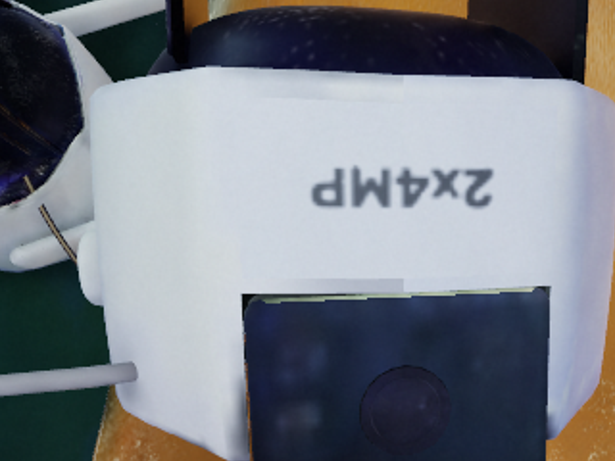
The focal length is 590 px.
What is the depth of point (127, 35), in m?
0.36
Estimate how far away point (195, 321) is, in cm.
10.0
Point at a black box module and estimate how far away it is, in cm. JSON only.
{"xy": [467, 404], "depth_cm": 10.5}
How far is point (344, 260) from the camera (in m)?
0.10
